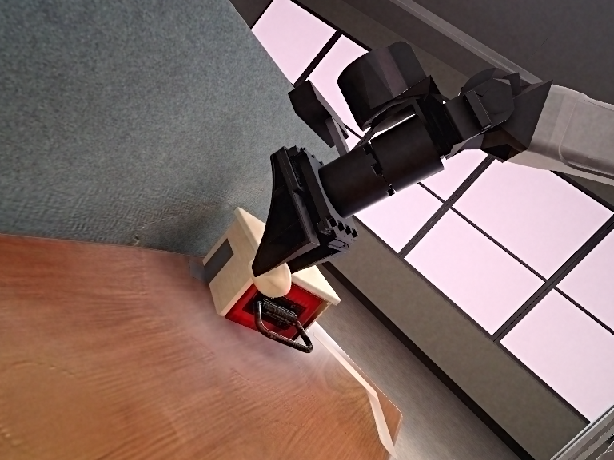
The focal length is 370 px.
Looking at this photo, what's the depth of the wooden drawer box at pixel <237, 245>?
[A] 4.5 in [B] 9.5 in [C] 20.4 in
[C]
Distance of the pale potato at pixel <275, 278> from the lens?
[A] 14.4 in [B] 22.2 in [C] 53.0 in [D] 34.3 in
[A]
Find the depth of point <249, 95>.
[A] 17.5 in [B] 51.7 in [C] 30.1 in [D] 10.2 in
[A]
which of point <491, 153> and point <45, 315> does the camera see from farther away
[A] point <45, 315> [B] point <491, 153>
[B]
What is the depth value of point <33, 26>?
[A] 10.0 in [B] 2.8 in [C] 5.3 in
[A]
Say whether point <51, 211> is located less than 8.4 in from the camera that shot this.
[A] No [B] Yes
[A]
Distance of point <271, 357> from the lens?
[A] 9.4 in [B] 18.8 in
[B]
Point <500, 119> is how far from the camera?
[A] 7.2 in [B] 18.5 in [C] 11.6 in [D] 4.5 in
[C]
